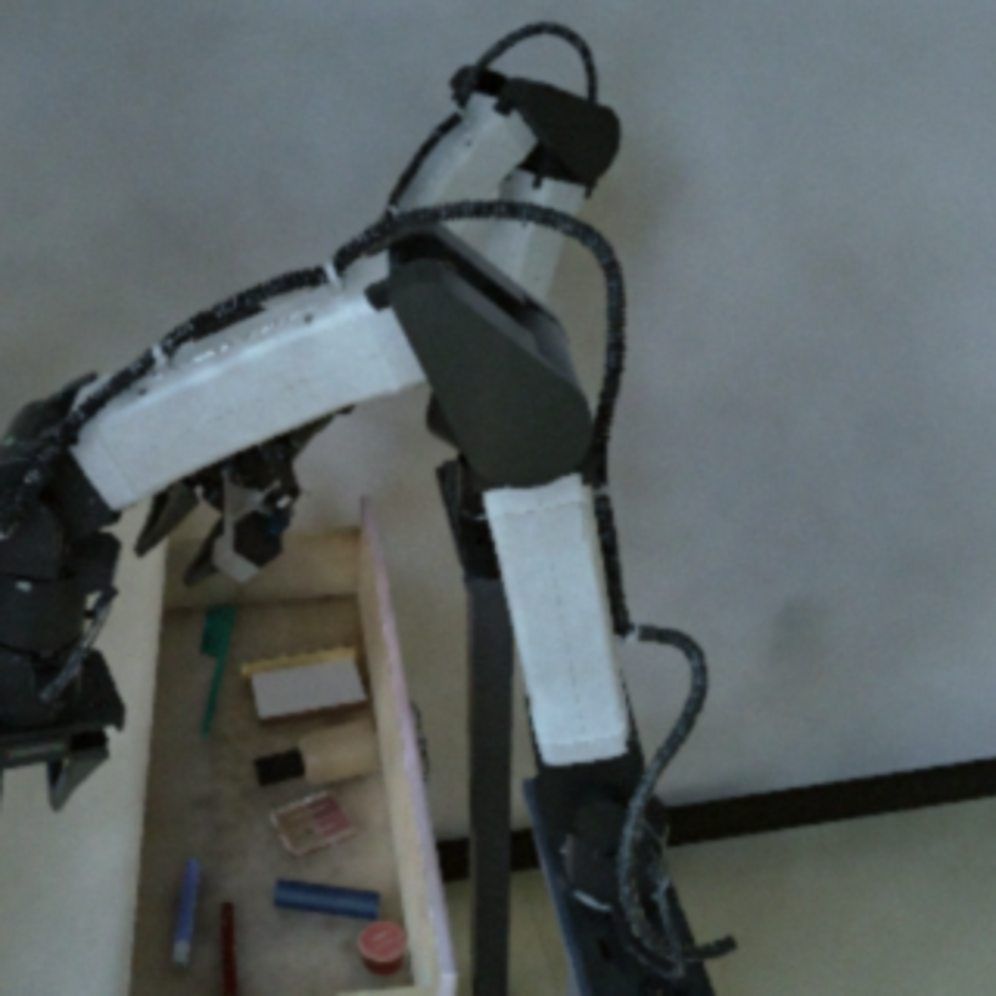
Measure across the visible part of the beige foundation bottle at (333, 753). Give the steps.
Real size ≈ 6.5 cm
Opposite edges: (305, 760), (376, 743)
Apparent size = √((376 − 305)² + (760 − 743)²) = 73 px
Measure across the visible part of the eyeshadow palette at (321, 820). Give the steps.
Real size ≈ 6.0 cm
Opposite edges: (280, 838), (344, 811)
Apparent size = √((344 − 280)² + (838 − 811)²) = 69 px
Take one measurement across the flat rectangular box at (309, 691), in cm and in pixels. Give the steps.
Real size ≈ 10.2 cm
Opposite edges: (255, 701), (360, 683)
Apparent size = √((360 − 255)² + (701 − 683)²) = 107 px
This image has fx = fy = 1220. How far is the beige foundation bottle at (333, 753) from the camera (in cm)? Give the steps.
Depth = focal length × real size / apparent size = 1220 × 6.5 / 73 = 108.6 cm
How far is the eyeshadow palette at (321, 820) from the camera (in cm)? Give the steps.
Depth = focal length × real size / apparent size = 1220 × 6.0 / 69 = 106.1 cm
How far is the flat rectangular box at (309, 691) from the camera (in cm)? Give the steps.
Depth = focal length × real size / apparent size = 1220 × 10.2 / 107 = 116.3 cm
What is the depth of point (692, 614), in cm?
156.1
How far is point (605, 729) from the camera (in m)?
0.694
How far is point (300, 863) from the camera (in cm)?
101.5
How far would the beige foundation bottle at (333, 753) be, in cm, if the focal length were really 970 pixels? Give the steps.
Depth = focal length × real size / apparent size = 970 × 6.5 / 73 = 86.4 cm
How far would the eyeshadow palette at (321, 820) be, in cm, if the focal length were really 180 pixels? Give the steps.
Depth = focal length × real size / apparent size = 180 × 6.0 / 69 = 15.7 cm
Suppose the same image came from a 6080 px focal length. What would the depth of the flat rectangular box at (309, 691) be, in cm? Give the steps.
Depth = focal length × real size / apparent size = 6080 × 10.2 / 107 = 579.6 cm
